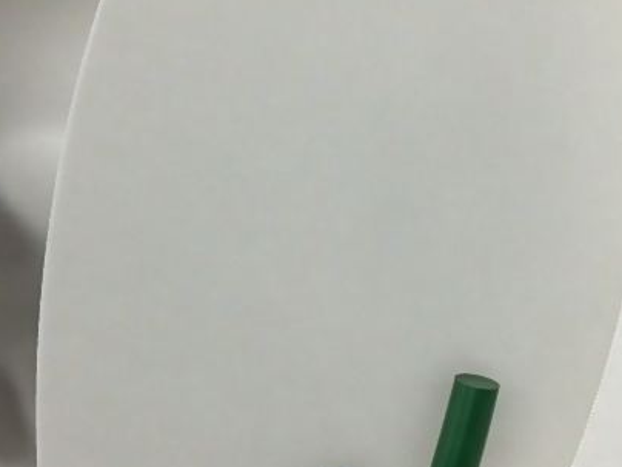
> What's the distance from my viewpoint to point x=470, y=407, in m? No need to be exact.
The camera is 0.15 metres from point x=470, y=407.
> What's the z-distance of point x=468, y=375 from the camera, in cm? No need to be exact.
Somewhere near 16 centimetres.
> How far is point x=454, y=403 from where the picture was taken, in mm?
About 155 millimetres.
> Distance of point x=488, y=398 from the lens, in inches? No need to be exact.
6 inches.
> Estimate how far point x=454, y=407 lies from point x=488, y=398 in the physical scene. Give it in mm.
Close to 12 millimetres.
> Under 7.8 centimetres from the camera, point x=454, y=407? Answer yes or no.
no
